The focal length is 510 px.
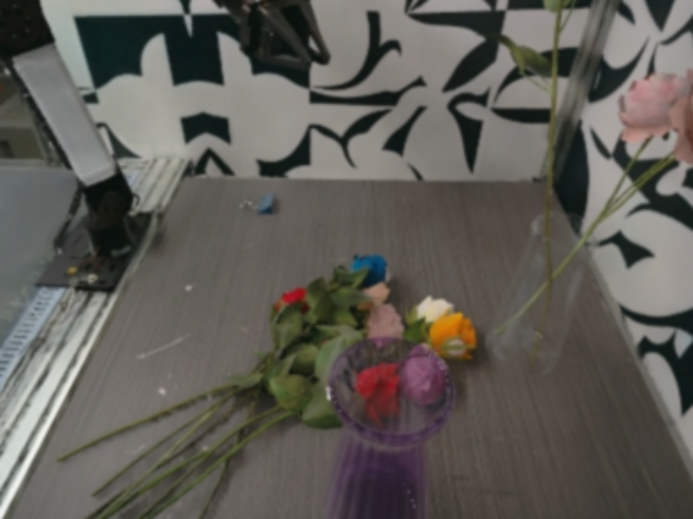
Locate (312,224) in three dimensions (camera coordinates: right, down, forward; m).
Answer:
(-0.064, -0.061, 0.903)

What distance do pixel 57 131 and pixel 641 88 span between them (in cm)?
67.1

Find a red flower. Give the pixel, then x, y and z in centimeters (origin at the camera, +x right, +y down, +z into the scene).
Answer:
(291, 307), at (-7.7, 6.4, 68.8)

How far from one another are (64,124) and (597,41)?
2.743ft

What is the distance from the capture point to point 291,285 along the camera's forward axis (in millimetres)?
781

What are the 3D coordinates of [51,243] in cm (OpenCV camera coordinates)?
(-51.3, -2.7, 84.2)

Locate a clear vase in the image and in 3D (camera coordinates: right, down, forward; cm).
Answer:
[535,329], at (21.4, 8.1, 61.9)

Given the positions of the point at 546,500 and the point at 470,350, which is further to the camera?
the point at 470,350

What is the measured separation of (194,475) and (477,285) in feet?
1.568

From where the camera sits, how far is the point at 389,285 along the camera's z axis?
78.7 centimetres

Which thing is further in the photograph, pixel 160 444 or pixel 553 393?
pixel 553 393

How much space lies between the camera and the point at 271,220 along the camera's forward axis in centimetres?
90.9

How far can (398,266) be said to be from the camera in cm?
82.1

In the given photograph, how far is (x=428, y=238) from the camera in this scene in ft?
2.879

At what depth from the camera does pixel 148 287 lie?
2.525 feet

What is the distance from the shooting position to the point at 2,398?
1.990 ft

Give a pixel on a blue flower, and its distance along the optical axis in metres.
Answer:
(361, 270), 0.707 metres

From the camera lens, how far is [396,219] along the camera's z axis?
3.012ft

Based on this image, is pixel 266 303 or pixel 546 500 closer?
pixel 546 500

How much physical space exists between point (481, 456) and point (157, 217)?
66.1 cm
